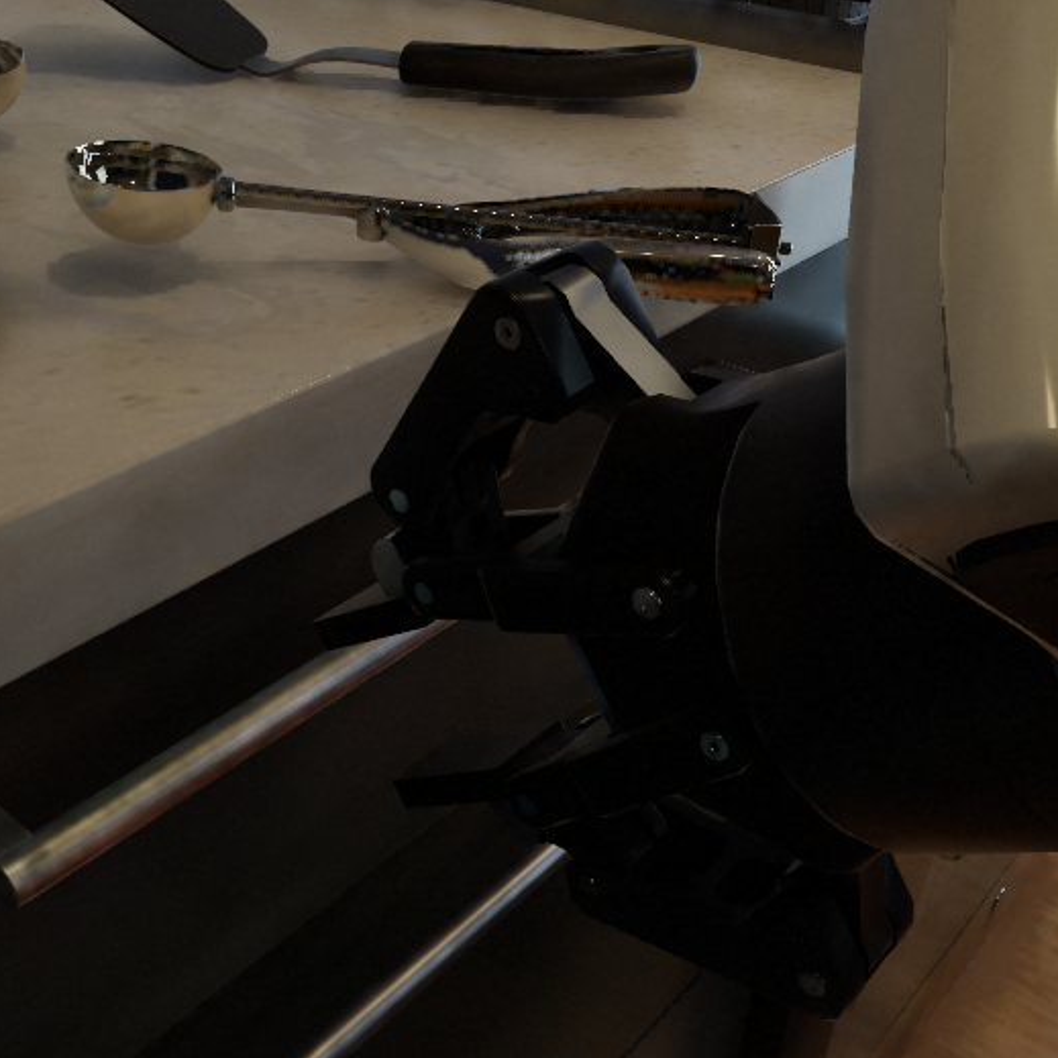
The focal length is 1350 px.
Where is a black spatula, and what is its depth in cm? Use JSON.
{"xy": [588, 72], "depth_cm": 53.2}
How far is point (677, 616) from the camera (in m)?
0.21
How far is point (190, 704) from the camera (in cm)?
37.2
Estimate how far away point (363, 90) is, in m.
0.56
